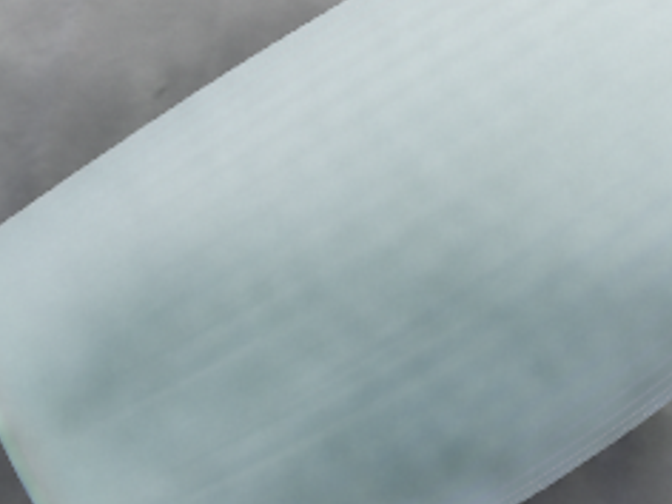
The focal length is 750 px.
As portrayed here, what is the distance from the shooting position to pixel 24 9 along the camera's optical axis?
6.86 inches

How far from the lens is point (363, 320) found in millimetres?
65

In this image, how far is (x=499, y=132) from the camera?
0.071 m

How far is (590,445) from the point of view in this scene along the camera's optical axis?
0.083 metres

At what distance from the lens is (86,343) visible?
0.204ft

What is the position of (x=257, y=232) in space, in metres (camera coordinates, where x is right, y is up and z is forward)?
(-0.007, 0.002, 0.066)

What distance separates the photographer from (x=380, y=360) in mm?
65

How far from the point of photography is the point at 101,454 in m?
0.060

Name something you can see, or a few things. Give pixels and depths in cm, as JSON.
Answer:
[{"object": "blue cup", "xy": [442, 146], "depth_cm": 7.0}]

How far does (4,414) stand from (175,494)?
1.6 centimetres

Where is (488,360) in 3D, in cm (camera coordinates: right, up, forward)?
(1.4, -1.0, 6.8)

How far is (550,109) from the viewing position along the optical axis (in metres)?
0.072

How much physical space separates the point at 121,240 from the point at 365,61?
0.101 ft
